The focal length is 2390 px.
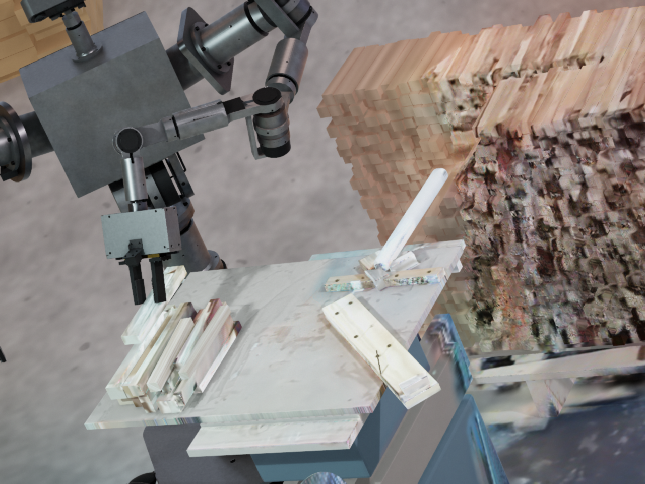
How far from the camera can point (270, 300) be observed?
4.585m

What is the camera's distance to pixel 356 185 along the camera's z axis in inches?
224.69

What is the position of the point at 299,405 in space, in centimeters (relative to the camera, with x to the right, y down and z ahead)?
(-4.2, 29.0, 422.8)

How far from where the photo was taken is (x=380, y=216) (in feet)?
18.827

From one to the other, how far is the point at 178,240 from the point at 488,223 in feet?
3.412

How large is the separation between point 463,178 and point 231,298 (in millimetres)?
821

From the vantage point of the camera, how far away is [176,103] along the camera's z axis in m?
4.827

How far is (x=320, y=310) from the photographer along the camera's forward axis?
14.697ft

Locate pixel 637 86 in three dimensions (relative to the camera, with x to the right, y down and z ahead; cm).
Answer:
(66.8, -33.0, 505.6)

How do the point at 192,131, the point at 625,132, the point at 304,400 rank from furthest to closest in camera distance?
the point at 625,132
the point at 192,131
the point at 304,400

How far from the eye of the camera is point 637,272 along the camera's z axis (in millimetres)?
5231

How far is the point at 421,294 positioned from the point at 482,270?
1.005 metres

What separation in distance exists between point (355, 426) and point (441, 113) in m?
1.501

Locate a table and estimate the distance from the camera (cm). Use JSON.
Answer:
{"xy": [283, 377], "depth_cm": 432.8}

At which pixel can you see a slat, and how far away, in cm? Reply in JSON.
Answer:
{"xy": [202, 319], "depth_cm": 447.3}

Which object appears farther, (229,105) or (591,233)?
(591,233)

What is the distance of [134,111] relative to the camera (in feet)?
15.790

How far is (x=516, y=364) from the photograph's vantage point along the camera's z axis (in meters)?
5.419
